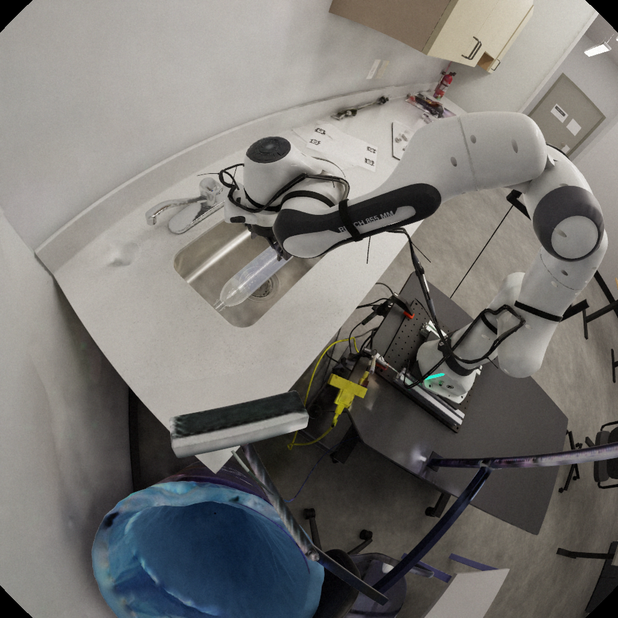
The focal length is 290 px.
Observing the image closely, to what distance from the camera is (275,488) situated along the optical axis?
0.381 metres

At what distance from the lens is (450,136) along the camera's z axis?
0.890 feet

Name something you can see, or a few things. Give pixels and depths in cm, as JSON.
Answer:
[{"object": "chrome faucet", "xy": [208, 200], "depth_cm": 67.0}, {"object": "clear water bottle", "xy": [243, 280], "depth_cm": 74.3}, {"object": "white paper sheet", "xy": [318, 140], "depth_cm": 97.4}]

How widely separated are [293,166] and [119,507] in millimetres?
735

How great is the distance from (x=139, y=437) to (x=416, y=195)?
4.815ft

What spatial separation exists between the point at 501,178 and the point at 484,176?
23mm

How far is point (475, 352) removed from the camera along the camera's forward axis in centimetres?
59.8

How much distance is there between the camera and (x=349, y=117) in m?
1.139

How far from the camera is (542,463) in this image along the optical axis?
366 mm

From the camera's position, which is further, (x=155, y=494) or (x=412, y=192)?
(x=155, y=494)

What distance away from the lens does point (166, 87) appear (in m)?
0.447

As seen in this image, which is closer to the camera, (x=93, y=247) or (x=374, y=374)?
(x=93, y=247)

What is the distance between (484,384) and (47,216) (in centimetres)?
139.8

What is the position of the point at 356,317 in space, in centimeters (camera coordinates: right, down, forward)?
(29.1, 4.9, 171.6)

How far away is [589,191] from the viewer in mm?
208

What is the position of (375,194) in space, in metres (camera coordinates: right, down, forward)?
(0.084, -0.145, 0.335)

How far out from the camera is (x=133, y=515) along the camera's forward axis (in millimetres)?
413

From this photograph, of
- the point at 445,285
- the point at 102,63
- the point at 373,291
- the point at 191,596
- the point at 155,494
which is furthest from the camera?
the point at 445,285
